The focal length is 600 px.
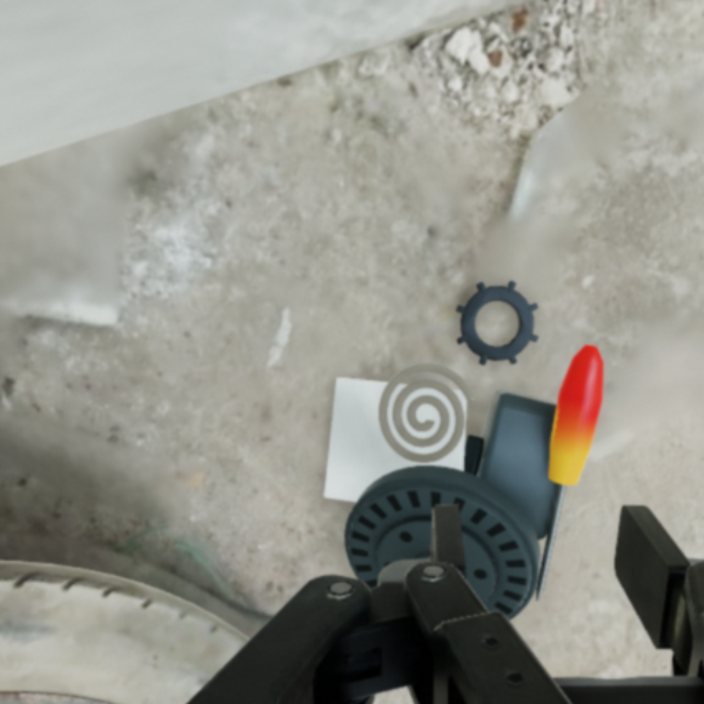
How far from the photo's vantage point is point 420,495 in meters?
0.33

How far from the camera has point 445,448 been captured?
34.5 cm

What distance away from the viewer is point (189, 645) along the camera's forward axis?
33.8 centimetres

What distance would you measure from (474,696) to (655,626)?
71 millimetres

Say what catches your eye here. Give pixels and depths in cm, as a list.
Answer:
- grey mosquito coil (453, 438): 34.3 cm
- black ring nut (526, 335): 36.7 cm
- red yellow screwdriver handle (583, 382): 30.2 cm

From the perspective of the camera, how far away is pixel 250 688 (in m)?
0.09

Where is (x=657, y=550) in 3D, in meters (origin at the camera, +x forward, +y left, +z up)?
(0.123, -0.071, -0.046)

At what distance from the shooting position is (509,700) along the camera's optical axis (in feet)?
0.24

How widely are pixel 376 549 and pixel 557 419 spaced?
13.5cm

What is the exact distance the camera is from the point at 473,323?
1.222 feet

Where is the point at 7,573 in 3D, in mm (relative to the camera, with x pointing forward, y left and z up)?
(325, 170, -118)

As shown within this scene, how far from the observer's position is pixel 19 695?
30.6cm

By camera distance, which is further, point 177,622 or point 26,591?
point 177,622

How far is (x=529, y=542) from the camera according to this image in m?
0.32

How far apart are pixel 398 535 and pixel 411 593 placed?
23.8cm

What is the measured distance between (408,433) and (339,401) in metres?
0.05
